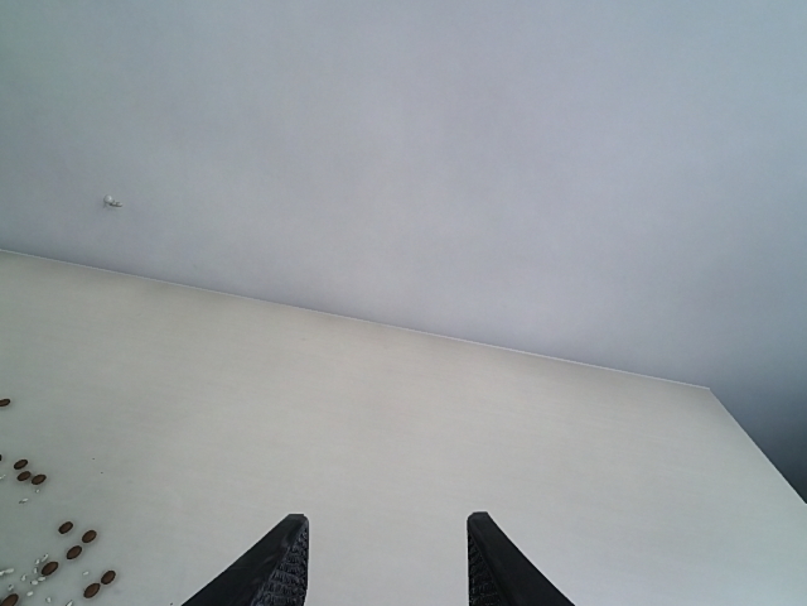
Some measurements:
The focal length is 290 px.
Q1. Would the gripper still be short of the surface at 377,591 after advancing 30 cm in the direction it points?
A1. no

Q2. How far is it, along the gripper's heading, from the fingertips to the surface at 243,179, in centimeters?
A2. Close to 25.8 cm.

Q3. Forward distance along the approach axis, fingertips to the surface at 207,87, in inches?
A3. The surface at 207,87: 8.0 in.

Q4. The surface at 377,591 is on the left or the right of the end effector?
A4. Left, judging by the image.

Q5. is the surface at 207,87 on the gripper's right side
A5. no

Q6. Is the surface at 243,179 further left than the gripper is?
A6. yes

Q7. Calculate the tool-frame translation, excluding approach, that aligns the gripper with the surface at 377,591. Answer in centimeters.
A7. It's 1.5 cm left and 14.6 cm down.

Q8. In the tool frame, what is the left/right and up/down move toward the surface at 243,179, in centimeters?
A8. It's 18.8 cm left and 22.9 cm up.

